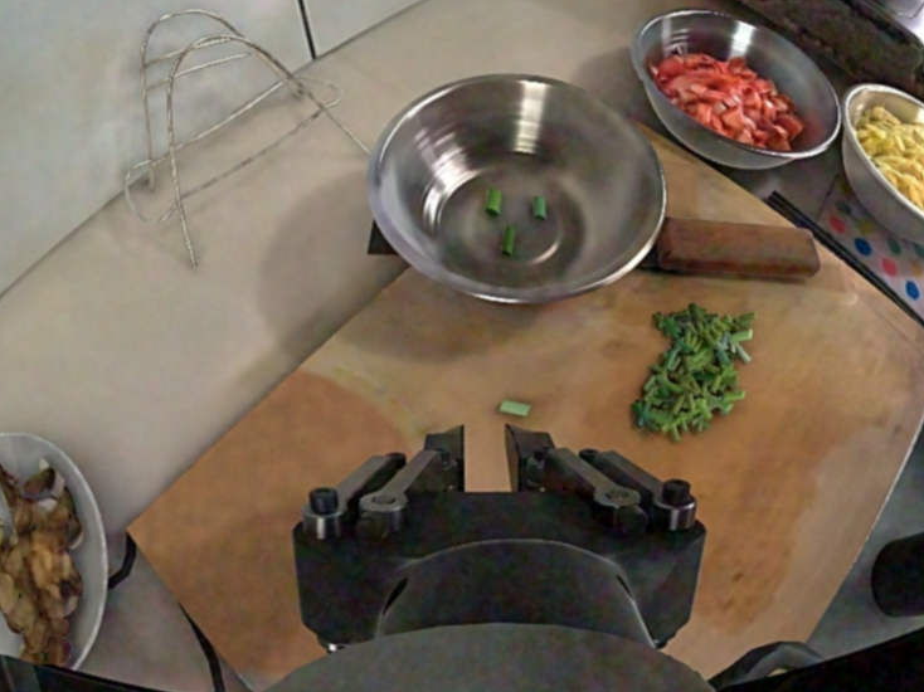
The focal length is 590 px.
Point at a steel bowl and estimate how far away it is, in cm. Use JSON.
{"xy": [579, 183], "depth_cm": 36.7}
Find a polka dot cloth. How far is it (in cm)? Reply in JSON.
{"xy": [910, 259], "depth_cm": 37.2}
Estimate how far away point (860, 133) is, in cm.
39.0
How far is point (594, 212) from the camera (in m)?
0.36
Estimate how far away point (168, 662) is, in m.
0.27
